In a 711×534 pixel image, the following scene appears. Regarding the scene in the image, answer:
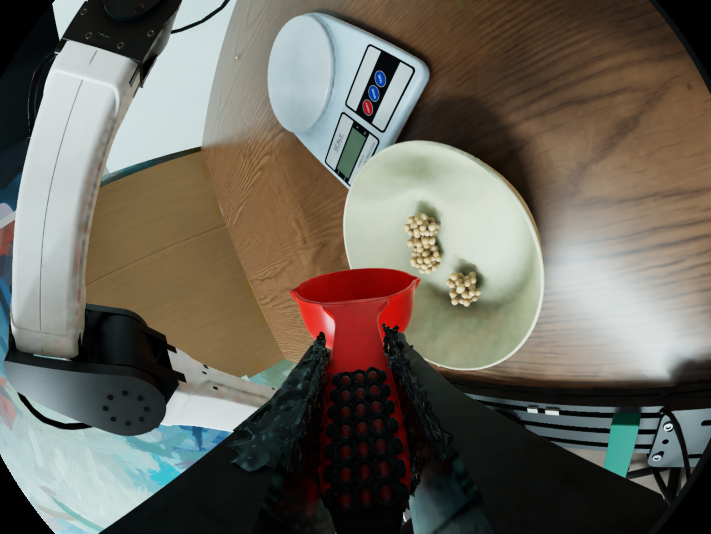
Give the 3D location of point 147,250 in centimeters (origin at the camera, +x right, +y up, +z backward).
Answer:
(-68.3, 5.4, -73.0)

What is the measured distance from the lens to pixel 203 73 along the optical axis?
1.673 feet

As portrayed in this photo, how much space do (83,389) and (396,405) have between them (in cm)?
19.1

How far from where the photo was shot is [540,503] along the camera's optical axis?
0.018 meters

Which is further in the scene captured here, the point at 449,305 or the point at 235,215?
the point at 235,215

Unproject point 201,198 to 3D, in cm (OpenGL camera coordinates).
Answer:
(-53.9, 23.8, -84.6)

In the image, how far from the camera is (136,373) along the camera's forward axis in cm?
13.2

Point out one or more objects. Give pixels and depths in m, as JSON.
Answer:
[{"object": "white kitchen scale", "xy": [336, 83], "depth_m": 0.224}]

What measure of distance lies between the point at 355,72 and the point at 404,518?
1.157m

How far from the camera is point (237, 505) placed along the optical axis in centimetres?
2.3

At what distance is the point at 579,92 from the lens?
10.6 cm

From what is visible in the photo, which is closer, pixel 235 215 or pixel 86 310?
pixel 86 310

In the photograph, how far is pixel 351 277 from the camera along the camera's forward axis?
18.0cm

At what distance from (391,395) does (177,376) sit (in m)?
0.193

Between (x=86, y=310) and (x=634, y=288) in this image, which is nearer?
(x=634, y=288)

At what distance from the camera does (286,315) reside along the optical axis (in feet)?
2.260

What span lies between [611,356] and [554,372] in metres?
0.057

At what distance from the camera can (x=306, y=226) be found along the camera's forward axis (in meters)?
0.429
